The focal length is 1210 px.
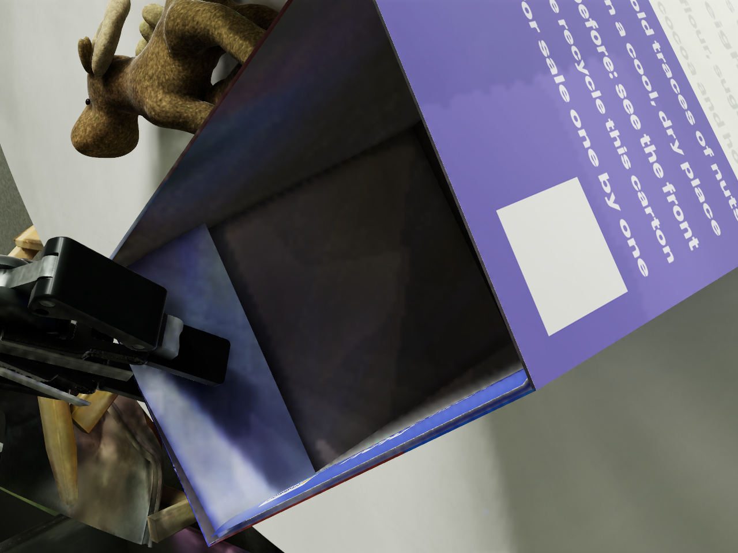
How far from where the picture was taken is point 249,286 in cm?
60.1

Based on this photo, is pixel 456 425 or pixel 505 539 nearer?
pixel 456 425

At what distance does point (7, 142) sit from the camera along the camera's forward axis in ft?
3.450

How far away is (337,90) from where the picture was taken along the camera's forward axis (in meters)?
0.516

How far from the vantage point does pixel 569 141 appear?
0.411m

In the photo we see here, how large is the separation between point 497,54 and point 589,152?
47 millimetres

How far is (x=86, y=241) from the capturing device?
1.006 metres

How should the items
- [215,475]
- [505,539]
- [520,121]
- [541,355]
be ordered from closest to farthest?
[541,355], [520,121], [215,475], [505,539]

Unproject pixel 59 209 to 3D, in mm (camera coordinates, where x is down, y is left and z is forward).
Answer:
(-57, 262, 1022)

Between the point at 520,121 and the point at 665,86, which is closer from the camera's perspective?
the point at 520,121

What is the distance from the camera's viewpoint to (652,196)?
16.82 inches

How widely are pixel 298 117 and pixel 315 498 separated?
16.91 inches

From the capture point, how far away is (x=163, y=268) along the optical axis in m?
0.570

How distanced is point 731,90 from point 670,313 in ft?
0.532

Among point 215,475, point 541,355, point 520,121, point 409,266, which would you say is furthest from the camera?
point 409,266

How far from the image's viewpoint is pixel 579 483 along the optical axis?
0.691 metres

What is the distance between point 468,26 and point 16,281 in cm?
21.2

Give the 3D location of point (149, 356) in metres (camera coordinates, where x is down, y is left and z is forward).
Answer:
(0.035, 0.096, 0.528)

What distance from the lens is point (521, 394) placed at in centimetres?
38.6

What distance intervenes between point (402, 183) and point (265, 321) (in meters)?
0.130

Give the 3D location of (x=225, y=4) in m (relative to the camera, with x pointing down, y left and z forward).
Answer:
(-0.170, 0.090, 0.755)

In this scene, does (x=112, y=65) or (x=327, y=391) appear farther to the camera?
(x=112, y=65)

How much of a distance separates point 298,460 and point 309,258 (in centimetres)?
11.2
